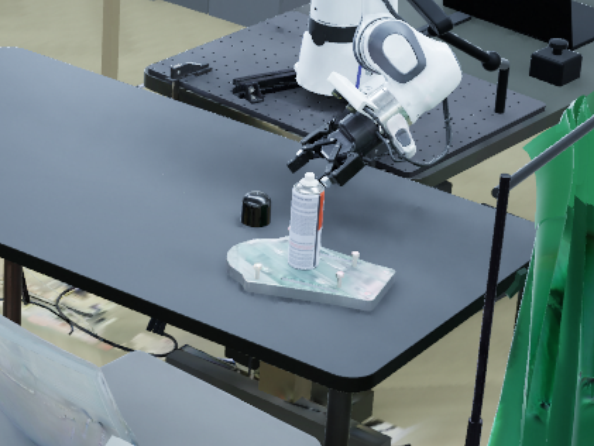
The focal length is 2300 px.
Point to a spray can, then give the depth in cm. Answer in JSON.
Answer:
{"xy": [302, 256], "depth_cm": 381.1}

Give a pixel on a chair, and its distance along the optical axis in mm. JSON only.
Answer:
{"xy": [71, 417], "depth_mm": 3605}

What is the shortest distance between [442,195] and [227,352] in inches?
40.15

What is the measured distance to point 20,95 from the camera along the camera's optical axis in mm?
4454

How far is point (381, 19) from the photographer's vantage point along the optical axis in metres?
4.051

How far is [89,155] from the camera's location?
4226 mm

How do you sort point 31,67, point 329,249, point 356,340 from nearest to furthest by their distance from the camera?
point 356,340, point 329,249, point 31,67

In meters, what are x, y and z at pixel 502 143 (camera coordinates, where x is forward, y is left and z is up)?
(4.456, -0.399, 0.155)

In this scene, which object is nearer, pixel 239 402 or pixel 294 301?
pixel 294 301

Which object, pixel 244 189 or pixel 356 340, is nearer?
pixel 356 340

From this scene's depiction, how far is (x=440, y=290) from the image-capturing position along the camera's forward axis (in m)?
3.843

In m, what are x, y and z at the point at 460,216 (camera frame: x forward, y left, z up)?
(4.100, -0.292, 0.011)

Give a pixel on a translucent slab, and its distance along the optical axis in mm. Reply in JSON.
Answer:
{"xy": [249, 268], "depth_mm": 3822}

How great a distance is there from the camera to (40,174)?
4143 mm

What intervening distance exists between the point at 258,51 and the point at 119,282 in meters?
1.050

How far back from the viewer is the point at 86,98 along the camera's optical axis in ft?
14.642

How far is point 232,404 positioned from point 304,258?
14.81 inches

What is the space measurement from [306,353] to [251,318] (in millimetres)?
138

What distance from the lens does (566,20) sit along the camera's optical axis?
483.1cm

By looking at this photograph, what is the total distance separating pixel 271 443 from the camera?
3945 mm

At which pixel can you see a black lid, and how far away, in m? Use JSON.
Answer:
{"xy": [260, 201], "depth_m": 3.993}
